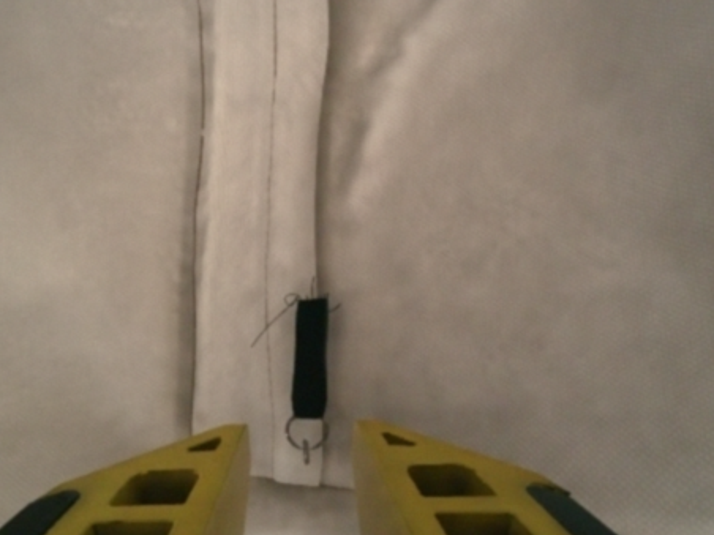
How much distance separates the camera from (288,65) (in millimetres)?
124

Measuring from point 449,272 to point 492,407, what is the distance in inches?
1.58

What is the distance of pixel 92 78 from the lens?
0.131 meters

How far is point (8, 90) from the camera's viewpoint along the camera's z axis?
4.95 inches

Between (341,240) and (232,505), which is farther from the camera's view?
(341,240)

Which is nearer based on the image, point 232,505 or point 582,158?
point 232,505

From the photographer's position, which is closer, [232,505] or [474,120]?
[232,505]

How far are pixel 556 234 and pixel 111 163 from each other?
0.140 m

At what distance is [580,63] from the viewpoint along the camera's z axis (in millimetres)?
130

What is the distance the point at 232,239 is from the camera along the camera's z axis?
0.406ft

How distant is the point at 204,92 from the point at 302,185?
53 millimetres

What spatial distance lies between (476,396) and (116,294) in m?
0.116

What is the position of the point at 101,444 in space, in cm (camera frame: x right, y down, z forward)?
(-8.1, 5.6, 12.0)

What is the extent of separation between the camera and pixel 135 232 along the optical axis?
131 mm

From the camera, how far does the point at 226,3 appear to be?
0.423ft

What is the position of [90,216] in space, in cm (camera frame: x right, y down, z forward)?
(-8.8, -1.7, 12.8)

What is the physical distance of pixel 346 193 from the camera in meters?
0.128

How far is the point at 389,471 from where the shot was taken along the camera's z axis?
6.5 centimetres

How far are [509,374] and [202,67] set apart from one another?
0.136m

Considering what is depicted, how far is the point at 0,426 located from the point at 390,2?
181mm

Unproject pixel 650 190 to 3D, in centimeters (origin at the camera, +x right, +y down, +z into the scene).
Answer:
(7.5, -2.0, 12.0)
